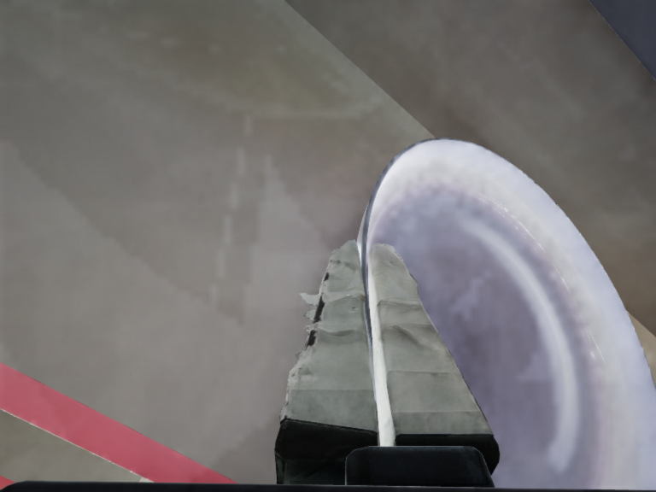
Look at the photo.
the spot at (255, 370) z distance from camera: 5.2 inches
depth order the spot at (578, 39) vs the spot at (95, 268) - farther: the spot at (578, 39)
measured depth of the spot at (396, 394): 2.7 inches
